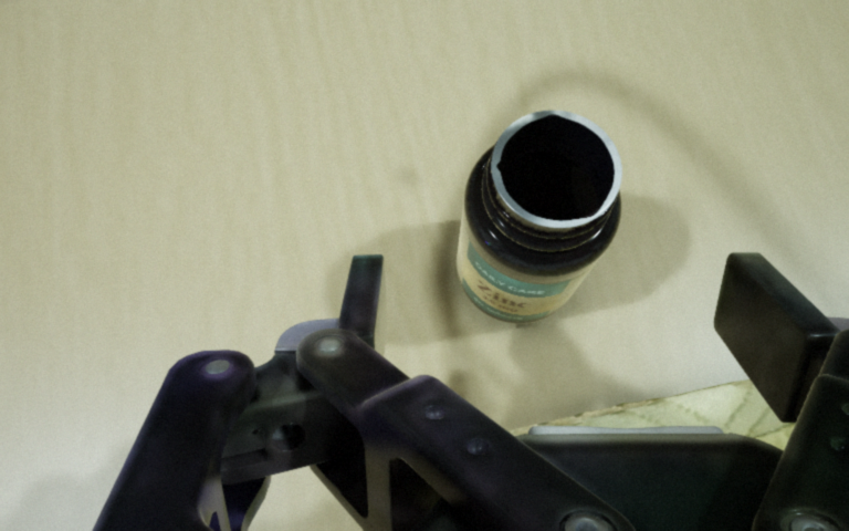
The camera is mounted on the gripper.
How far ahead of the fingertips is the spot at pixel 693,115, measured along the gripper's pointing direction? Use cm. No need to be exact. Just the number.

12

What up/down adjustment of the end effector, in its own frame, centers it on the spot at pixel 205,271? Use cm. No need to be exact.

4 down

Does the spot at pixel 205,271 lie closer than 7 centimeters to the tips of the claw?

no

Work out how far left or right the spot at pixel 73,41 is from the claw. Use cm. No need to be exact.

19 left

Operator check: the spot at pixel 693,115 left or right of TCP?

right

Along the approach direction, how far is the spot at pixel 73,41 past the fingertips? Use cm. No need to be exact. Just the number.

15

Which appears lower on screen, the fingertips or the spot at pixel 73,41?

the fingertips

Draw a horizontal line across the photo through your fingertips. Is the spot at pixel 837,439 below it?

yes

